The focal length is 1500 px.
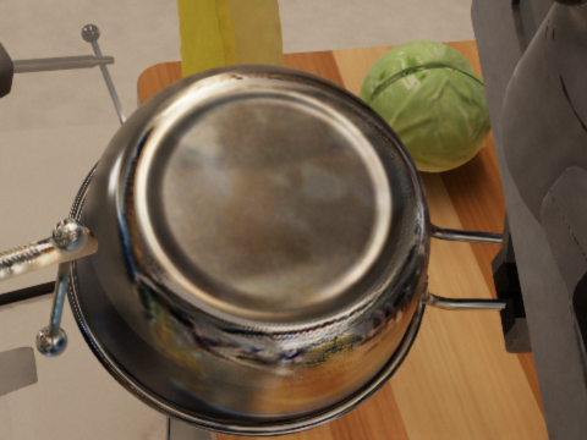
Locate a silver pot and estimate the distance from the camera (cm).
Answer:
(297, 329), 45.7 cm

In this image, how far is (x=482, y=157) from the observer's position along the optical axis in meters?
0.736

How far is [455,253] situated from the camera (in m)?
0.685

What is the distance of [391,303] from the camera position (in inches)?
18.52

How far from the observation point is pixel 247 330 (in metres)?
0.455

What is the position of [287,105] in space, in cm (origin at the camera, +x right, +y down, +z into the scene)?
(-0.2, -3.7, 49.1)

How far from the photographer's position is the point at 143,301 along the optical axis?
459 mm

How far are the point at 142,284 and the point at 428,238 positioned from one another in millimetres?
96

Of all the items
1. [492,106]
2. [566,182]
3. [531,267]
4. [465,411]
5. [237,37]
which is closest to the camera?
[566,182]

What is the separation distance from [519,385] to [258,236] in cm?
20.3

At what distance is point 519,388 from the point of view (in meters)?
0.629

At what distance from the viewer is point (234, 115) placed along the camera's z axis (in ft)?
1.595

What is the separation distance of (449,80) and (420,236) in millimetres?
215

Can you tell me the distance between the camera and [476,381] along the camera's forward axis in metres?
0.630

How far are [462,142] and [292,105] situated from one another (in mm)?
213

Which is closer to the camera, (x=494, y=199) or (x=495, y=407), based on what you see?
(x=495, y=407)

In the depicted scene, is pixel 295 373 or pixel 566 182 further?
pixel 295 373

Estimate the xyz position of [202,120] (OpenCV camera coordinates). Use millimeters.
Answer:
(-29, -32, 483)
